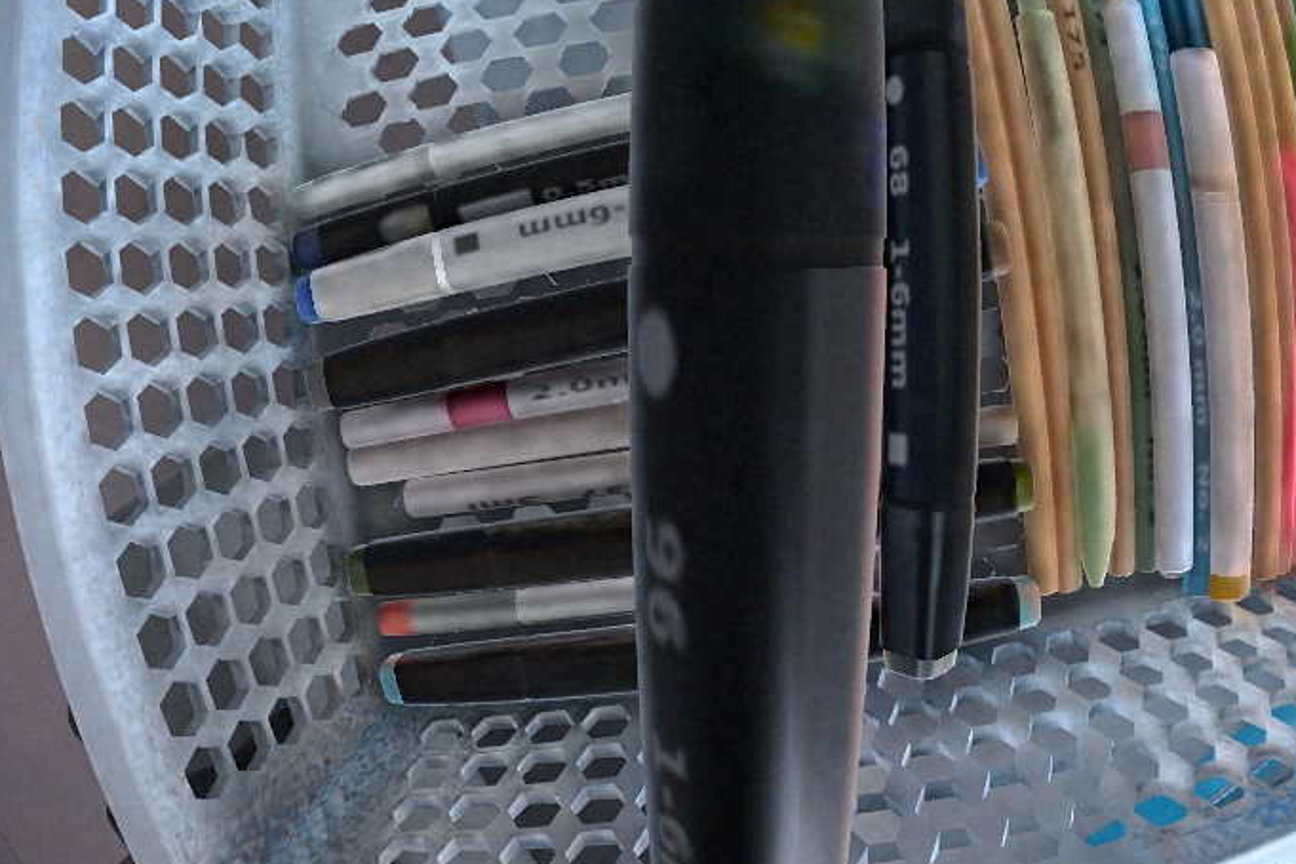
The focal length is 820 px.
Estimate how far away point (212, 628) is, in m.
0.418
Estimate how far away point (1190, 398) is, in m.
0.166
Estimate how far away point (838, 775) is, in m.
0.061
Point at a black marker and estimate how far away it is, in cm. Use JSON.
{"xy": [737, 453], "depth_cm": 4.9}
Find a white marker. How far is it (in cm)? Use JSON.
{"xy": [568, 244], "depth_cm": 16.0}
